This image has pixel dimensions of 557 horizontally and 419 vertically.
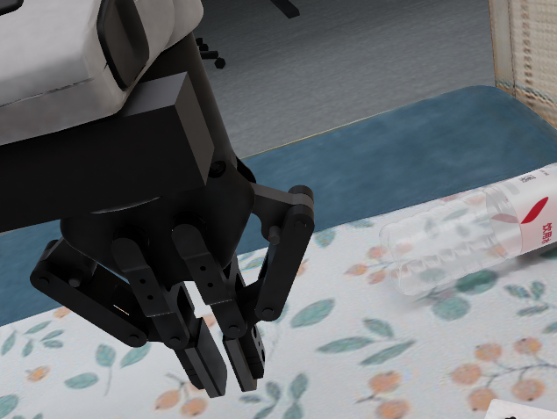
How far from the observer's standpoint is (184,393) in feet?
1.821

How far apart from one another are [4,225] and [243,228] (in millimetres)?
105

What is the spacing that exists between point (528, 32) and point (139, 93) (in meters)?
0.743

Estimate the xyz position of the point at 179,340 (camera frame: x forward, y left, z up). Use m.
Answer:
(0.312, 0.046, -0.061)

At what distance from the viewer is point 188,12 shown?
0.238 metres

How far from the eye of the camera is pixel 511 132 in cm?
77.0

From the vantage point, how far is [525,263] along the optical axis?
1.866 feet

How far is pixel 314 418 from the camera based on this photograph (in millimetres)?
490

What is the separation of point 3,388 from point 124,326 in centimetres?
38.4

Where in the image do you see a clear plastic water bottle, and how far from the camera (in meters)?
(496, 214), 0.543 meters

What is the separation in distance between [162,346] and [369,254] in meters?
0.212

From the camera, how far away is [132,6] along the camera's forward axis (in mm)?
203

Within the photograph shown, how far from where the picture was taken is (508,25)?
85.3 centimetres

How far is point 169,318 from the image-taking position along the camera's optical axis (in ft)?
1.008

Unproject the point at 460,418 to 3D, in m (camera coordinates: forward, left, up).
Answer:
(0.452, -0.126, -0.144)
